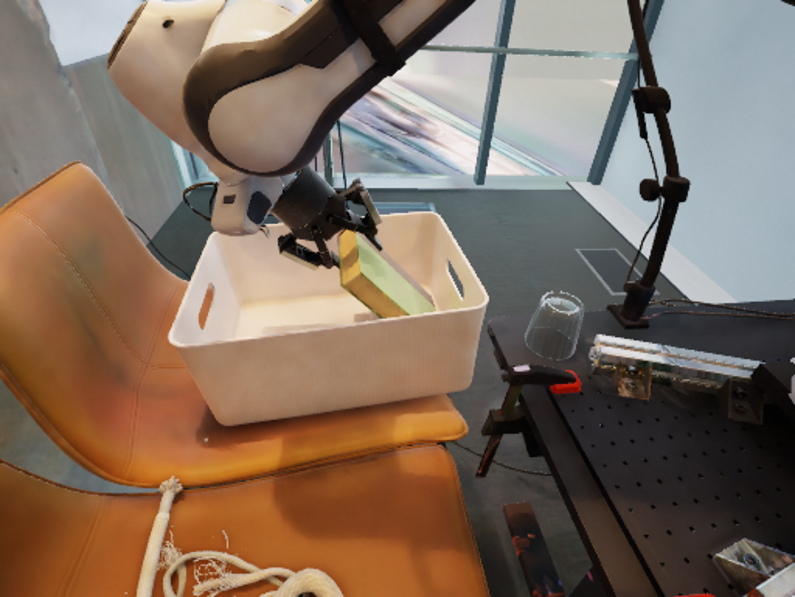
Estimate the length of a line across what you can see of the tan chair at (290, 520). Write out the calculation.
True size ≈ 33.5 cm
Edges: (169, 520), (470, 520)
Size in pixels = 470 - 169 = 301 px
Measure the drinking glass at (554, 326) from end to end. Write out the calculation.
True size ≈ 10.1 cm
Edges: (545, 357), (566, 292)
Size in pixels = sqrt((566 - 545)^2 + (357 - 292)^2) = 68 px
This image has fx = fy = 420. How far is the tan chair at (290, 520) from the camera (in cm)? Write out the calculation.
Distance = focal length * true size / size in pixels = 420 * 33.5 / 301 = 46.7 cm
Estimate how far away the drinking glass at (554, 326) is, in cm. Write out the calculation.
Distance = focal length * true size / size in pixels = 420 * 10.1 / 68 = 62.4 cm
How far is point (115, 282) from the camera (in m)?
0.599
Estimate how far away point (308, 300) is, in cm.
78.1
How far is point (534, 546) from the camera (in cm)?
100.9
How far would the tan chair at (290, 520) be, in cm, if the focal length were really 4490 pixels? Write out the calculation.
Distance = focal length * true size / size in pixels = 4490 * 33.5 / 301 = 499.7 cm
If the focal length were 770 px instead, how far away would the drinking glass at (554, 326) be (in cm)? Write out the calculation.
Distance = focal length * true size / size in pixels = 770 * 10.1 / 68 = 114.4 cm
